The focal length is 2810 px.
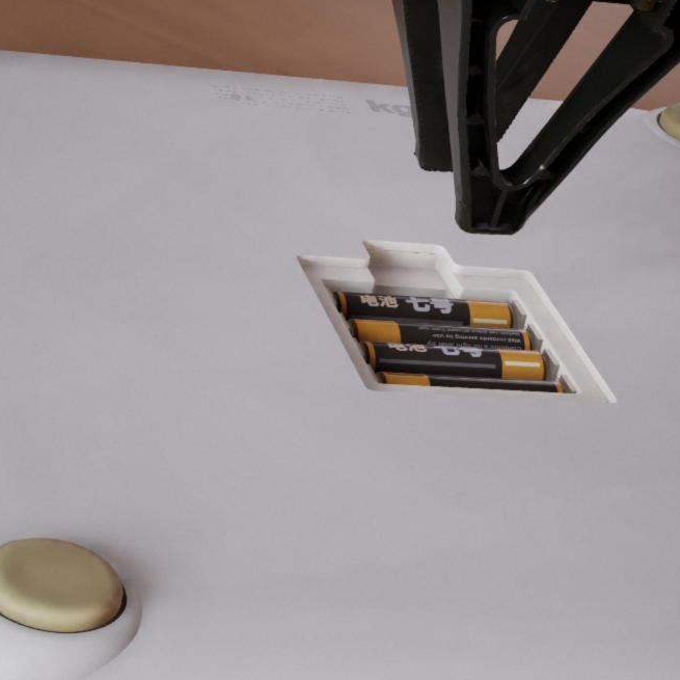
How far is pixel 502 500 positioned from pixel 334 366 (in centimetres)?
5.5

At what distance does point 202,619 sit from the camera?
508mm

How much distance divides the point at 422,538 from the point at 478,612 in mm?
25

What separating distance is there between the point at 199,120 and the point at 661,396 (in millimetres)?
147

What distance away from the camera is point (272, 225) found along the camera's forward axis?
657 mm

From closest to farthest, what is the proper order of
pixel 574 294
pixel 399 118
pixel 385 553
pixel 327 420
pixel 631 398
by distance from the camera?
pixel 385 553 → pixel 327 420 → pixel 631 398 → pixel 574 294 → pixel 399 118

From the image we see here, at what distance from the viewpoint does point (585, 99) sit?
596 millimetres

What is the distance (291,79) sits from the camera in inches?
29.20

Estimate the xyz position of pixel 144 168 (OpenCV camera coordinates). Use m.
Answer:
(-0.046, -0.041, 0.669)

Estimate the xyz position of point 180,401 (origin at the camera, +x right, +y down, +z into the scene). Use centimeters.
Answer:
(-3.3, 1.3, 57.5)

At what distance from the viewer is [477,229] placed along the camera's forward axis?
0.608 metres

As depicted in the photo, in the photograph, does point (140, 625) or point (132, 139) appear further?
point (132, 139)

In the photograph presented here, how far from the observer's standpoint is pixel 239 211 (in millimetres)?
660

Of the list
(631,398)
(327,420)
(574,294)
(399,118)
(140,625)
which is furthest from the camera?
(399,118)

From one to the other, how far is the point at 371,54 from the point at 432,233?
0.528 ft

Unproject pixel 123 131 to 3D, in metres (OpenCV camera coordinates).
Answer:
(-0.053, -0.051, 0.685)

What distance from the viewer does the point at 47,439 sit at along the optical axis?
55.1 centimetres

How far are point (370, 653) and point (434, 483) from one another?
0.064 metres

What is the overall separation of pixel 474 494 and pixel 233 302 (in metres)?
0.082

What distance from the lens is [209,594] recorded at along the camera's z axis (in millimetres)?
515

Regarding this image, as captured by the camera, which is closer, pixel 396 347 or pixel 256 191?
pixel 396 347

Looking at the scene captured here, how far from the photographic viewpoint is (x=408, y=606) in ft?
1.727

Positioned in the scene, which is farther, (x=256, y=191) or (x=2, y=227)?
(x=256, y=191)
